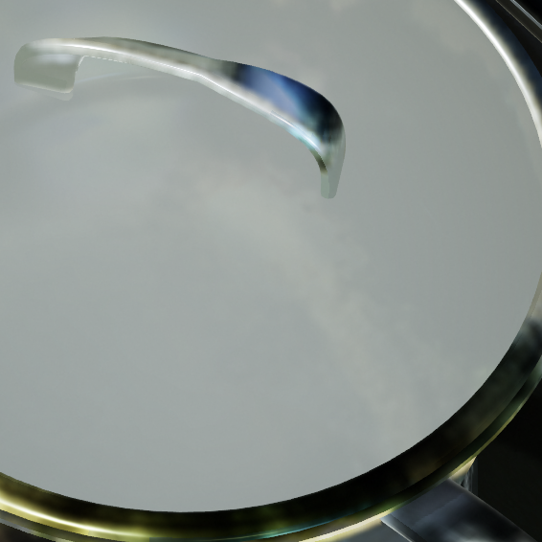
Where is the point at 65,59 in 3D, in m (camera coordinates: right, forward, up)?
(-0.052, 0.347, 0.054)

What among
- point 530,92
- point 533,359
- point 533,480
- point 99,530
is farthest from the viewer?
point 533,480

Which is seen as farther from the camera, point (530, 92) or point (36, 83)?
point (530, 92)

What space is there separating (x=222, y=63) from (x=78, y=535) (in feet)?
0.389

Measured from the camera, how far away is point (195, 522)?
1.034 feet

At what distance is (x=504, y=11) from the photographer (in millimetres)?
430

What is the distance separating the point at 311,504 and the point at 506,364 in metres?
0.063

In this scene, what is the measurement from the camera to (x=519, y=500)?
0.440 m

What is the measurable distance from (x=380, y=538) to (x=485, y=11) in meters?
0.156

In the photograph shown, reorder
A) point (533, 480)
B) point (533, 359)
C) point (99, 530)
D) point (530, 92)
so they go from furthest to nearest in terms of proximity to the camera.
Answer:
1. point (533, 480)
2. point (530, 92)
3. point (533, 359)
4. point (99, 530)

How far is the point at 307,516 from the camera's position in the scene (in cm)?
31.9

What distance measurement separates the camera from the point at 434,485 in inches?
13.00

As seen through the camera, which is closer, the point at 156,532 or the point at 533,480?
the point at 156,532

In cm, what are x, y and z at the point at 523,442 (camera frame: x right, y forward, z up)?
(8.4, 45.1, -5.7)

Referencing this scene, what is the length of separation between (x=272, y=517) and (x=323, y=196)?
0.084 metres

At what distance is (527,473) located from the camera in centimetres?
44.6

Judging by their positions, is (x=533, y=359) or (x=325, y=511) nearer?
(x=325, y=511)

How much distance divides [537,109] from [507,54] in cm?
2.1

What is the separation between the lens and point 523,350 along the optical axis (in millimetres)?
345

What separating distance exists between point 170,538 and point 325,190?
96 mm

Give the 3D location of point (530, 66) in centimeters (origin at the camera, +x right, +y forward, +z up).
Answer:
(7.5, 39.2, 5.9)

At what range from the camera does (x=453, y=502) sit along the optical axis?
1.094ft

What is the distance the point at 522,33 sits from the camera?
1.405ft
